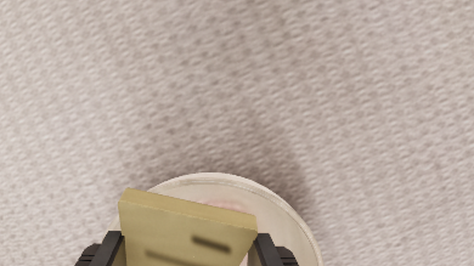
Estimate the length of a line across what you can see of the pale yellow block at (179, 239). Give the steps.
True span ≈ 4.3 cm
Edge pixels: (120, 226), (246, 254)
Span in pixels = sqrt((246 - 120)^2 + (254 - 226)^2) = 129 px
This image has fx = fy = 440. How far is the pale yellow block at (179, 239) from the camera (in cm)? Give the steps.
Depth = focal length * true span / span in pixels = 440 * 4.3 / 129 = 14.7 cm
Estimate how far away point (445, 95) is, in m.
0.225
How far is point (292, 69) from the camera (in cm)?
23.1
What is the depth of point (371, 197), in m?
0.253
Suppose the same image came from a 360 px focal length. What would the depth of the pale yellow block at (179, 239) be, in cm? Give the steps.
Depth = focal length * true span / span in pixels = 360 * 4.3 / 129 = 12.0 cm
